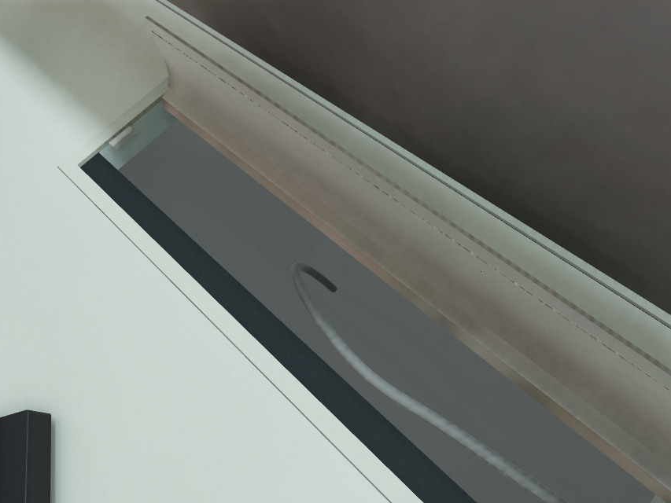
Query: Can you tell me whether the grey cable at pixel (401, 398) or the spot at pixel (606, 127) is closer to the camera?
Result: the spot at pixel (606, 127)
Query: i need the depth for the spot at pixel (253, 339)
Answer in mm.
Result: approximately 252 millimetres
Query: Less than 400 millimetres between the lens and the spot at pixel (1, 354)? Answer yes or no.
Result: yes
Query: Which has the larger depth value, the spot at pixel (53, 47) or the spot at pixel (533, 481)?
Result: the spot at pixel (53, 47)
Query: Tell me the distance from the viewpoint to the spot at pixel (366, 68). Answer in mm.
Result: approximately 238 millimetres
